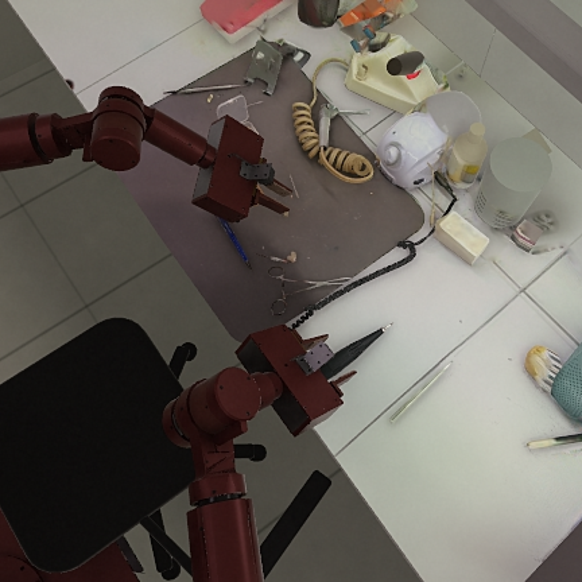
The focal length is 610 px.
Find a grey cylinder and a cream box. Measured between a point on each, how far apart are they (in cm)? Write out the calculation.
Grey cylinder: at (523, 166), depth ~ 95.5 cm
Cream box: at (457, 240), depth ~ 101.2 cm
Gap in the image plane ~ 14.5 cm
Depth gap = 101.2 - 95.5 = 5.7 cm
Distance = sqrt(gap in the image plane**2 + depth gap**2) = sqrt(14.5**2 + 5.7**2) = 15.6 cm
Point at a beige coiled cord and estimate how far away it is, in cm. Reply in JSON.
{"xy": [309, 142], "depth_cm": 107.2}
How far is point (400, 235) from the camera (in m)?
1.054
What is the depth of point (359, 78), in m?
1.108
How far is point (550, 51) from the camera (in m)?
0.572
